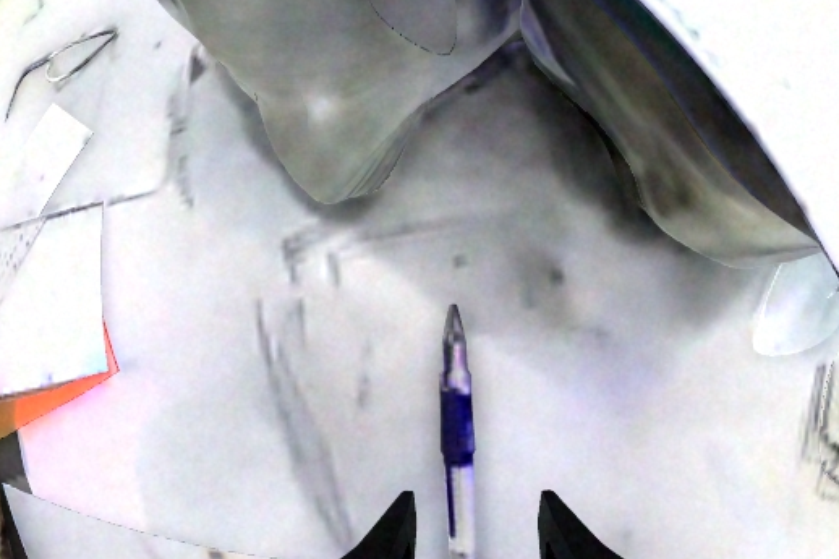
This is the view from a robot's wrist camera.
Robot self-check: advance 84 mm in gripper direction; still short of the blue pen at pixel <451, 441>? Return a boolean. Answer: False
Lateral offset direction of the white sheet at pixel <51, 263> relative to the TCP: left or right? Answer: Left
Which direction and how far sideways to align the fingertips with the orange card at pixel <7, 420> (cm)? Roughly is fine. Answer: Left 26 cm
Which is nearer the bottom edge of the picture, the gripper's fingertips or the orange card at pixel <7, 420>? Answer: The gripper's fingertips
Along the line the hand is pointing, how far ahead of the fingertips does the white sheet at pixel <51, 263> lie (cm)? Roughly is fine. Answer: About 6 cm
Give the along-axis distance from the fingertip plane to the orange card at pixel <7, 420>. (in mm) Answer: About 24 mm
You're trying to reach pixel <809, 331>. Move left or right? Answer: Right
